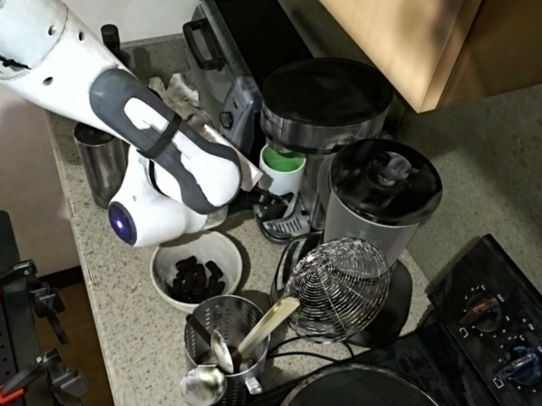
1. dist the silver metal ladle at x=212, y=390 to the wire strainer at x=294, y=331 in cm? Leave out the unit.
12.8
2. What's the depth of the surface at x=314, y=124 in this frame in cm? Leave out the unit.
79.3
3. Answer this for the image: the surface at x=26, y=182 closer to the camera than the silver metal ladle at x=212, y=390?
no
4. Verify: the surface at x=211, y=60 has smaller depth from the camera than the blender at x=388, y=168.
no
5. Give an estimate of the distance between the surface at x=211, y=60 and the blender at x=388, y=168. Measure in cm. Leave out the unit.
51.5
